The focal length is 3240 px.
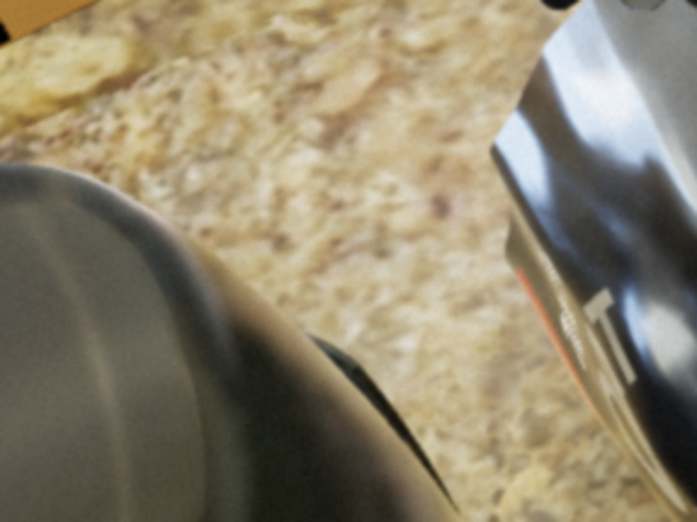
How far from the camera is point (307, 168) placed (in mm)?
1270

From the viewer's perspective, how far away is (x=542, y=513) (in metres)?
1.153

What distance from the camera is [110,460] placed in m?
0.827

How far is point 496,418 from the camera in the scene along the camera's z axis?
46.48 inches

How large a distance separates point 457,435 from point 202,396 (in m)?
0.359

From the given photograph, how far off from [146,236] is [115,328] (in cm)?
3.1

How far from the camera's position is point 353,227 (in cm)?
124.8

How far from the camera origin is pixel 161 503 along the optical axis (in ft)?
2.676

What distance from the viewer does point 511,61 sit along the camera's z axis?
4.154 ft

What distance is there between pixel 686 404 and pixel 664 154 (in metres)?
0.073

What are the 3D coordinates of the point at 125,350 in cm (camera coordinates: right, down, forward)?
(-5.8, 2.3, 84.4)

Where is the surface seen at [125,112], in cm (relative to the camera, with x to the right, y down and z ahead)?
(-9.0, -6.0, 131.6)

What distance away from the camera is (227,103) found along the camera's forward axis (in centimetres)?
130.1

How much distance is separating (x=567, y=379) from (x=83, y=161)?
24.1cm

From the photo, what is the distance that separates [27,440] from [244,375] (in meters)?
0.058

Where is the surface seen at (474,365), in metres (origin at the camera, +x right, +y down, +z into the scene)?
(0.047, 0.039, 1.196)

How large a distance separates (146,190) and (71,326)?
1.442ft

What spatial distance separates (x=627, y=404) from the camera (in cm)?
97.9
